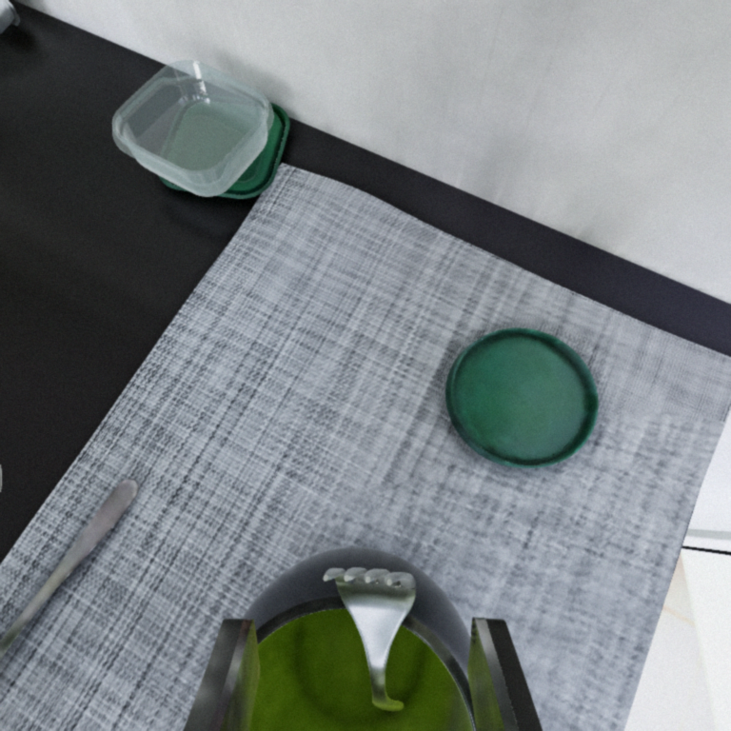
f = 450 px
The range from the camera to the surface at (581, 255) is 31 centimeters.
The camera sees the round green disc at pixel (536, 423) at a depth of 27 centimeters.
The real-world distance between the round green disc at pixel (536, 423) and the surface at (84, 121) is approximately 40 centimeters.
